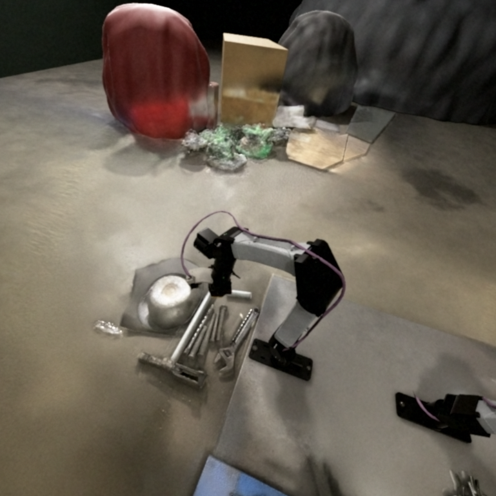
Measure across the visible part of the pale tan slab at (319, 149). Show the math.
Real span ≈ 43.1 cm
Opposite edges: (287, 143), (343, 155)
Span in the image = √((343 − 287)² + (155 − 143)²) = 57 px
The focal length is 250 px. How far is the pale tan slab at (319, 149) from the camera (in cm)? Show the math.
Depth = focal length × real span ÷ span in the image = 250 × 43.1 ÷ 57 = 189.0 cm
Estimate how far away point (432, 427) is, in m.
0.71
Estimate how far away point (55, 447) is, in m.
0.59
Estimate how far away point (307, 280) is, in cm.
47.2
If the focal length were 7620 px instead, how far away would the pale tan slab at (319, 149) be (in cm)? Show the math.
Depth = focal length × real span ÷ span in the image = 7620 × 43.1 ÷ 57 = 5761.8 cm
